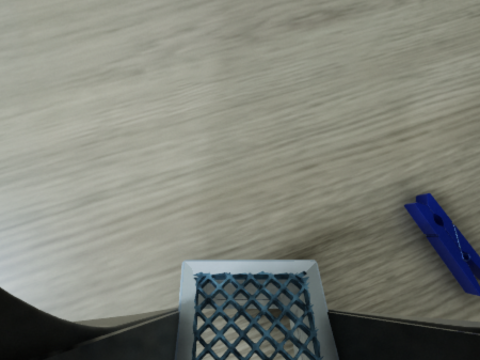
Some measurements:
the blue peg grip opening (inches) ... 0.5
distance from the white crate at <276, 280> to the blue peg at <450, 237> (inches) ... 3.7
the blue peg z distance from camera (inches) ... 5.1
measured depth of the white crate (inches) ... 3.3
